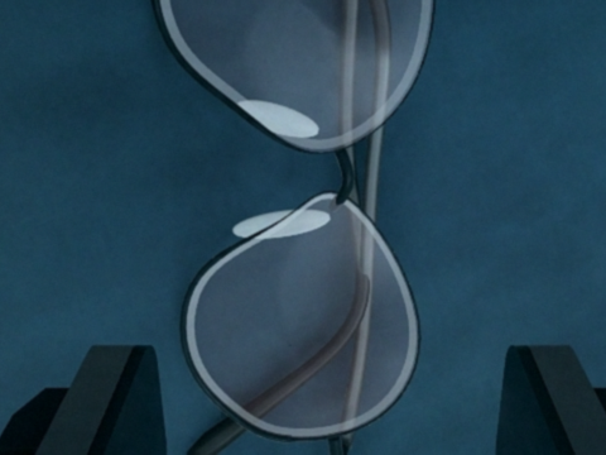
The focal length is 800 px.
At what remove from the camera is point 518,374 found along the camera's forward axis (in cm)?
9.2

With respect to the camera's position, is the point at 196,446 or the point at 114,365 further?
the point at 196,446

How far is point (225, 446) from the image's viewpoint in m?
0.172

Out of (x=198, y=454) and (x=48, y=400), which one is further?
(x=198, y=454)

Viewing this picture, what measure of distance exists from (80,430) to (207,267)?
0.236 ft

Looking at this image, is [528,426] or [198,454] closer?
[528,426]

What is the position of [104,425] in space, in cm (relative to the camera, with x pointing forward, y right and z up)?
(8.2, -2.0, -2.0)

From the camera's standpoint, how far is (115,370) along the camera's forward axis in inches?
3.55

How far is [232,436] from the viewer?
0.171m

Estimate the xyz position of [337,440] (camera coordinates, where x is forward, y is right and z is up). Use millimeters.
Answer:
(168, 7, -45)

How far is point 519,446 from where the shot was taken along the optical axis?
91 millimetres

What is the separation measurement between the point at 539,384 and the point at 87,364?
51mm

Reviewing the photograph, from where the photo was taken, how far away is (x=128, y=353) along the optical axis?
9.3 centimetres

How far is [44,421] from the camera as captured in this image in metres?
0.089

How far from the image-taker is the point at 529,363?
0.090 meters

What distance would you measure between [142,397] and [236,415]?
0.255ft

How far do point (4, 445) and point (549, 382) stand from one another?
0.193 feet
